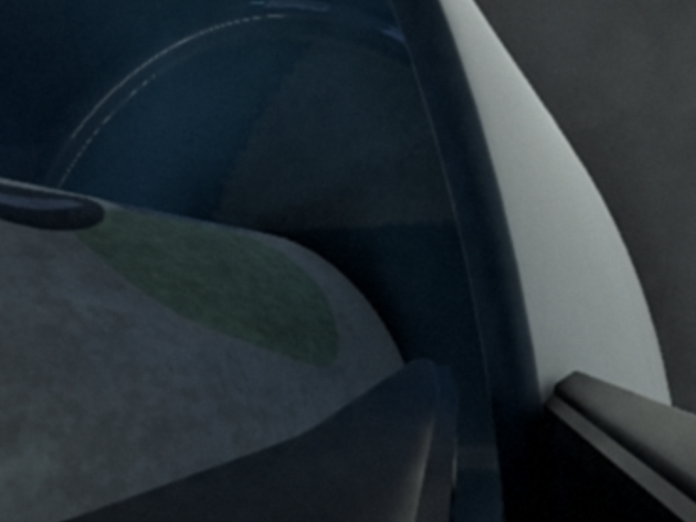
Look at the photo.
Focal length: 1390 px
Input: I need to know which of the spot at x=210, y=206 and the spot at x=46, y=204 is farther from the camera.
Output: the spot at x=210, y=206
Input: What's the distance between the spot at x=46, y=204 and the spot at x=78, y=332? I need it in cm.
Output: approx. 1.9 centimetres
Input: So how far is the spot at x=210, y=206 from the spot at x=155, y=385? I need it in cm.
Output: approx. 6.0 centimetres
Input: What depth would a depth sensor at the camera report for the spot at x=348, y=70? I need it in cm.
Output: approx. 16.4 centimetres
